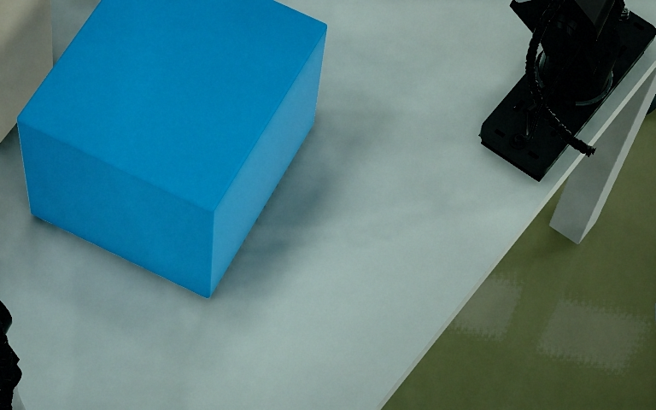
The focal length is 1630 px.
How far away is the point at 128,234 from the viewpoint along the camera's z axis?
131.6 cm

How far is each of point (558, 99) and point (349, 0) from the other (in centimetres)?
22.2

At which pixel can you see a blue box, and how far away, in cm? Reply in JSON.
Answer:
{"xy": [172, 143], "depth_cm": 124.6}

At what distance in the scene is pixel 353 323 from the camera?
1348 mm

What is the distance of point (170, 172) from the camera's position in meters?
1.233

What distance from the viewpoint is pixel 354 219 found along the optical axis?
1.398 meters

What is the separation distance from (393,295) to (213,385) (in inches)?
6.77

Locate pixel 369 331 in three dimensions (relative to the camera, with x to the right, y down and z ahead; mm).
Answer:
(34, 105, 1346)

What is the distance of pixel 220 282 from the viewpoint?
4.452ft

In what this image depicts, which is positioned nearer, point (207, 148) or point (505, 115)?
point (207, 148)

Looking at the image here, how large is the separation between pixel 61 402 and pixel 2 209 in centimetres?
18.4

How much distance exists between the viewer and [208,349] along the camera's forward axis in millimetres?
1325

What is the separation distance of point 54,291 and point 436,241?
325mm

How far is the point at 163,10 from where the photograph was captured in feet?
4.289

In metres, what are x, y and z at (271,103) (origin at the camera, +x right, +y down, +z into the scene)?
(-0.044, -0.079, 1.271)

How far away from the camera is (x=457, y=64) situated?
1.488 m

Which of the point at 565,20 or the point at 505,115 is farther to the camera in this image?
the point at 505,115

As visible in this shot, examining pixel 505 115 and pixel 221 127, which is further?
pixel 505 115
